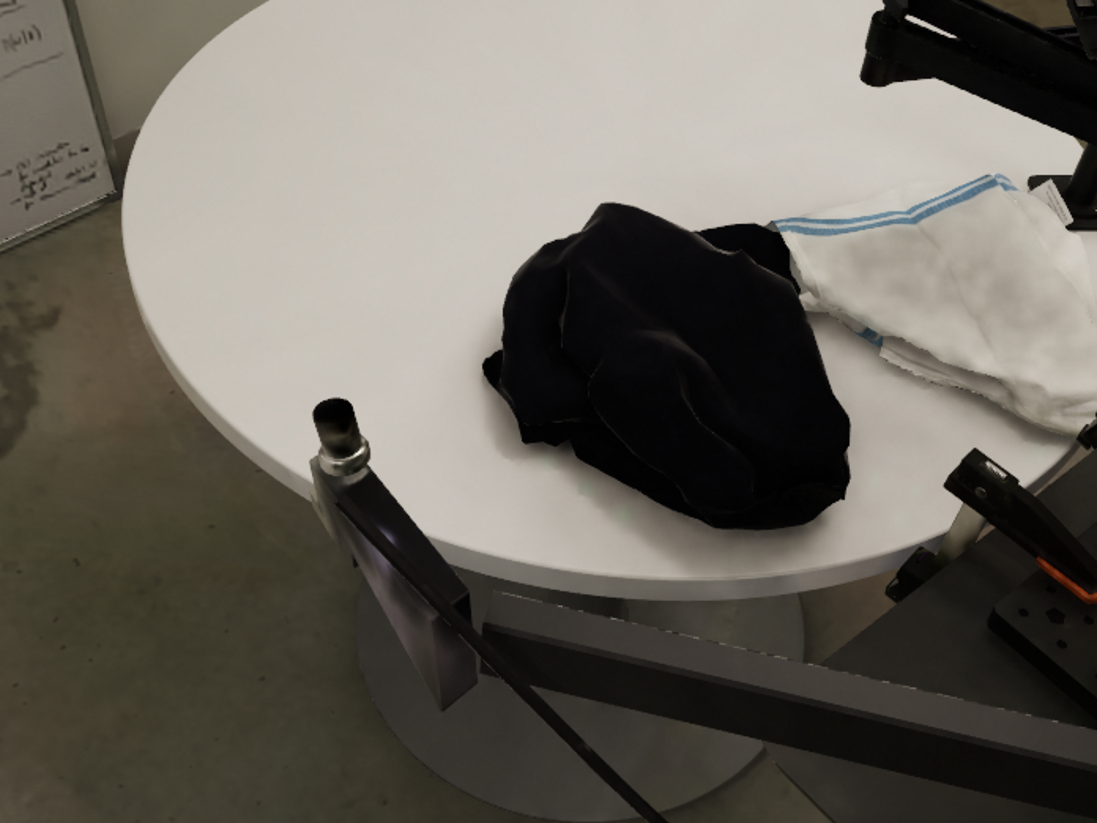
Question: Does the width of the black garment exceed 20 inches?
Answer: No.

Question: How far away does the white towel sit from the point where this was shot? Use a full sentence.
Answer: The camera is separated from the white towel by 42.2 inches.

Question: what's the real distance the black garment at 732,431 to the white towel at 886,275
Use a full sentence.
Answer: The real-world distance between the black garment at 732,431 and the white towel at 886,275 is approximately 11.2 inches.

